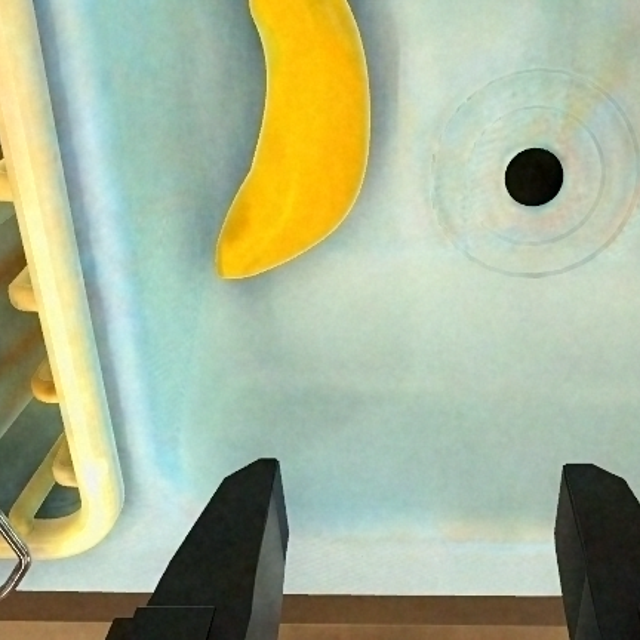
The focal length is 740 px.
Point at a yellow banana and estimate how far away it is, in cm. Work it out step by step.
Pixel: (313, 140)
Endpoints: (259, 135), (368, 150)
Apparent size = √((368 - 259)² + (150 - 135)²) = 110 px
Physical size ≈ 2.7 cm
Depth = focal length · physical size / apparent size = 740 · 2.7 / 110 = 18.2 cm
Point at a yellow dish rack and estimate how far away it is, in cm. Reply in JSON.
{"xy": [82, 388], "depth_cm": 16.7}
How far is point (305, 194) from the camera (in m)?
0.184
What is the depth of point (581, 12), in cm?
19.4
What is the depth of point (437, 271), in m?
0.229
